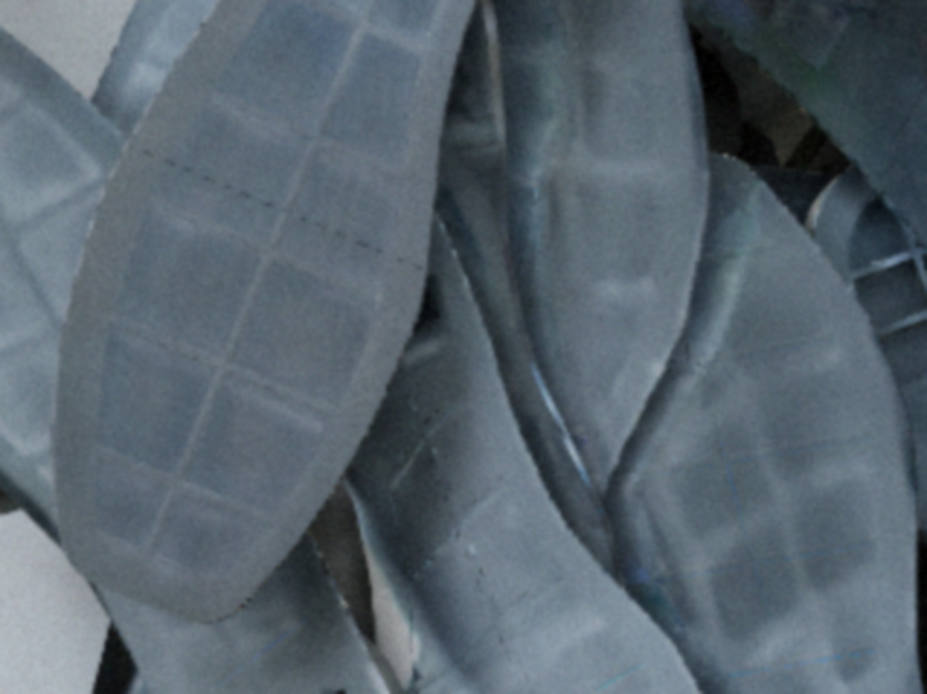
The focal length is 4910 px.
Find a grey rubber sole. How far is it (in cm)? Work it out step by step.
Pixel: (294, 213)
Opposite edges: (116, 163), (429, 267)
Apparent size = sqrt((429 - 116)^2 + (267 - 163)^2) = 330 px
True size ≈ 8.8 cm
Distance = focal length * true size / apparent size = 4910 * 8.8 / 330 = 130.9 cm
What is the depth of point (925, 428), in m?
1.448
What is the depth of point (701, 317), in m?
1.387
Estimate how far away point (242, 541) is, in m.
1.326
